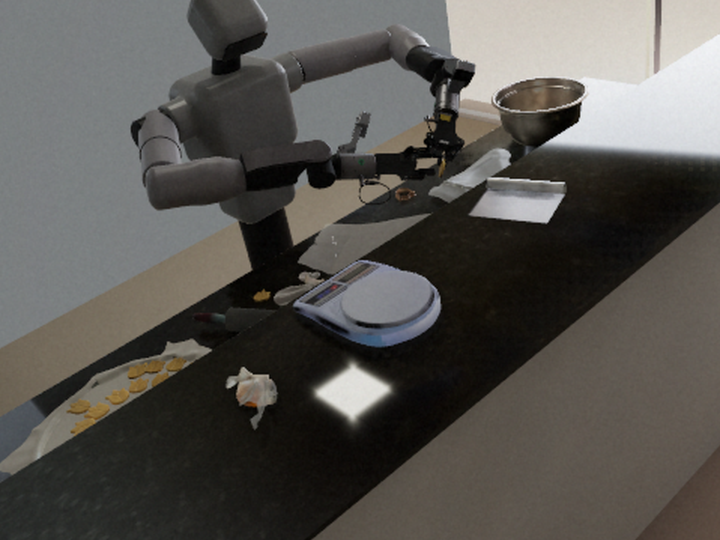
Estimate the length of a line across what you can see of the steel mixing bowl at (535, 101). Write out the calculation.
Physical size ≈ 24.8 cm
Edges: (502, 126), (585, 84)
Size in pixels = √((585 − 502)² + (126 − 84)²) = 93 px
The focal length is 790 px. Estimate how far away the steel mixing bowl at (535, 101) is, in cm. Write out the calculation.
Depth = focal length × physical size ÷ size in pixels = 790 × 24.8 ÷ 93 = 210.7 cm
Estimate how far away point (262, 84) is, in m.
1.88
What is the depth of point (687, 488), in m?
2.17
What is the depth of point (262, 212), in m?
2.02
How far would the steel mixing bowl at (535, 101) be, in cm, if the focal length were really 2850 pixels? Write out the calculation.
Depth = focal length × physical size ÷ size in pixels = 2850 × 24.8 ÷ 93 = 760.0 cm
